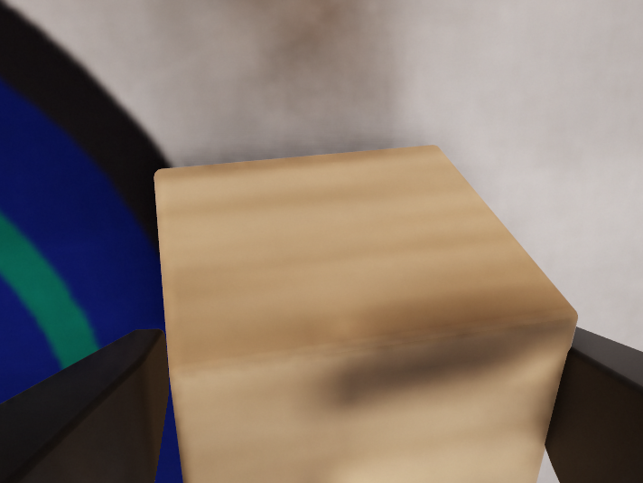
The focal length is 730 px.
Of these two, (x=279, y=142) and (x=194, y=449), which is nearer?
(x=194, y=449)

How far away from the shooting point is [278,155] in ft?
0.45

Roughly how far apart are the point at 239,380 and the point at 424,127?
0.248ft

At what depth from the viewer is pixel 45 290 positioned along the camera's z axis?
0.14m

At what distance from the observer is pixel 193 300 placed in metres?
0.09

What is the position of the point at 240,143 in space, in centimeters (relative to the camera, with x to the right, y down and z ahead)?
(-1.5, -1.8, 13.4)

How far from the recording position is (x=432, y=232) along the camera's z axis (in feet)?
0.34

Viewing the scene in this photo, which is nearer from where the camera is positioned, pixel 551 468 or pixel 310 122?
pixel 310 122

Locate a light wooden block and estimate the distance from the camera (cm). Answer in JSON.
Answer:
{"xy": [322, 264], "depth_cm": 9.7}

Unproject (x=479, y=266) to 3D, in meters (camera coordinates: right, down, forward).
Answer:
(0.021, 0.003, 0.097)

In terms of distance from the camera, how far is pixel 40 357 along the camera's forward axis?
149 millimetres

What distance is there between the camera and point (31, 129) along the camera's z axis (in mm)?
125

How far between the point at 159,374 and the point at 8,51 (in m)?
0.06

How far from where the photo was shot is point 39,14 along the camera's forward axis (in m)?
0.12

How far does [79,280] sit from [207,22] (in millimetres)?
56

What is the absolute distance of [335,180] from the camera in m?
0.12

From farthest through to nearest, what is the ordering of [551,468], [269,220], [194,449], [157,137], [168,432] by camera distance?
[551,468], [168,432], [157,137], [269,220], [194,449]

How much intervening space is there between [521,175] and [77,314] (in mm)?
95
